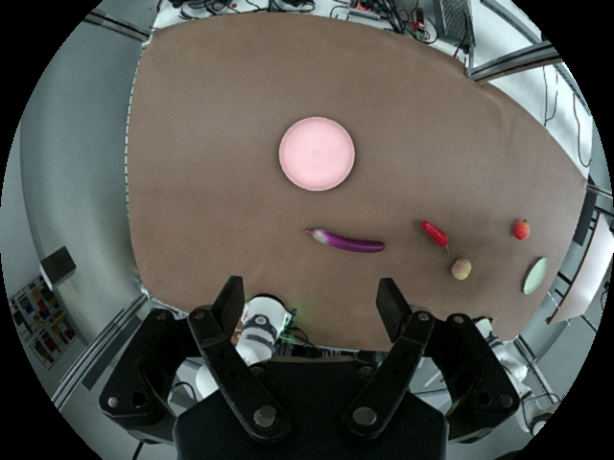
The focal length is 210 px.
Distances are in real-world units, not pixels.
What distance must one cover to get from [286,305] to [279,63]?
80.4cm

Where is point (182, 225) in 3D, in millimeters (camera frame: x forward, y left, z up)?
(664, 441, 15)

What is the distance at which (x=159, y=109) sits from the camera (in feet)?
1.687

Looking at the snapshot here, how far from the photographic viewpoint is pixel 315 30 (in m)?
0.415

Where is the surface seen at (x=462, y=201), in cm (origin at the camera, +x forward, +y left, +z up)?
(57.0, -52.0, 9.4)

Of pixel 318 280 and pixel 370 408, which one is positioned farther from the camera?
pixel 318 280

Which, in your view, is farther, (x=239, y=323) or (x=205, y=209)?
(x=239, y=323)

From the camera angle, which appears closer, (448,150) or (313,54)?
(313,54)

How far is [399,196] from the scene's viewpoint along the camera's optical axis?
0.584 metres

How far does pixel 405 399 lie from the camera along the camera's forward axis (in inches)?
1.80

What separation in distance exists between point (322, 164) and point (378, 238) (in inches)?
11.15

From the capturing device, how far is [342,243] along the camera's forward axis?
60.8 centimetres

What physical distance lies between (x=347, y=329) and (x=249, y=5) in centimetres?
124.6

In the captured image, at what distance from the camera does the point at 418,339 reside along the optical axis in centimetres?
6.8

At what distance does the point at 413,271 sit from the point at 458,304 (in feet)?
1.116

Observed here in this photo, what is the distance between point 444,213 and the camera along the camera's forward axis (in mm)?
590

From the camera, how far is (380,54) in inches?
16.98
